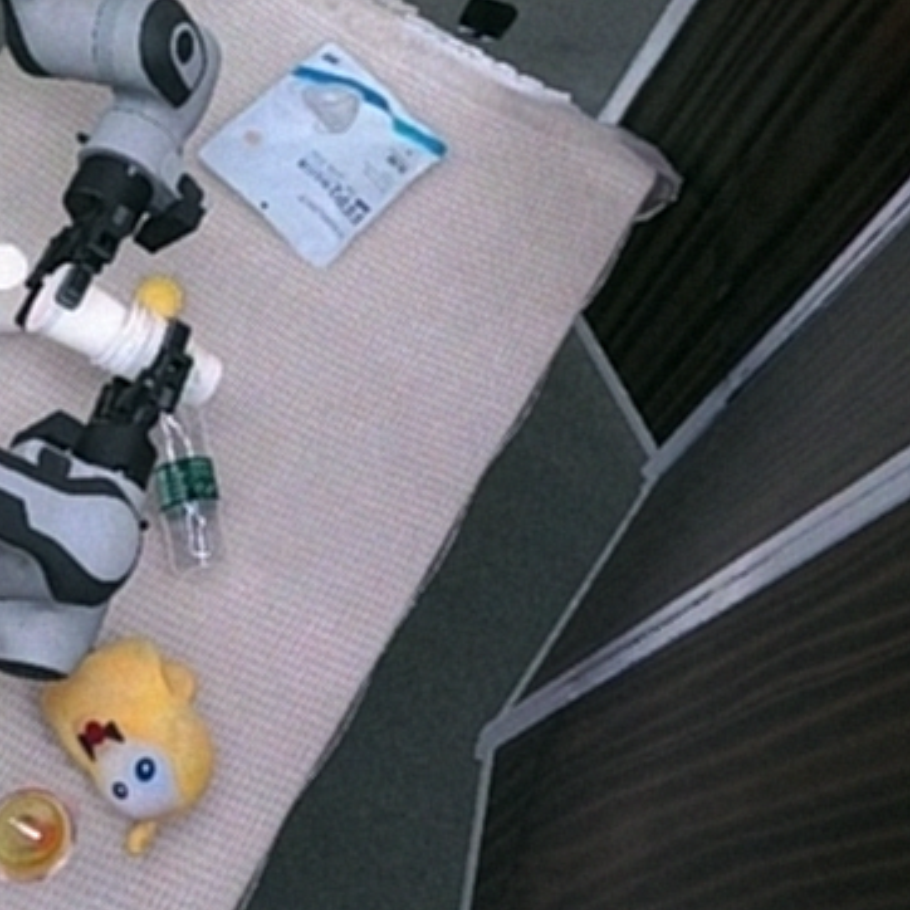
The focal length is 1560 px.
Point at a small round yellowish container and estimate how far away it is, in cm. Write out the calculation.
Location: (36, 833)
Opposite edges: (30, 787), (30, 884)
Size in the image = 884 − 787 = 97 px
True size ≈ 8.6 cm
Distance = focal length × true size ÷ size in the image = 1560 × 8.6 ÷ 97 = 138.3 cm
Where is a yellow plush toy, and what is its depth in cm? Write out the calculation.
Location: (152, 720)
Opposite edges: (95, 653), (188, 810)
Size in the image = √((188 − 95)² + (810 − 653)²) = 182 px
True size ≈ 16.2 cm
Distance = focal length × true size ÷ size in the image = 1560 × 16.2 ÷ 182 = 138.9 cm
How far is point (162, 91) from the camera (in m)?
1.450
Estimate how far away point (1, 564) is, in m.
1.198
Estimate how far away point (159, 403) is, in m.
1.363
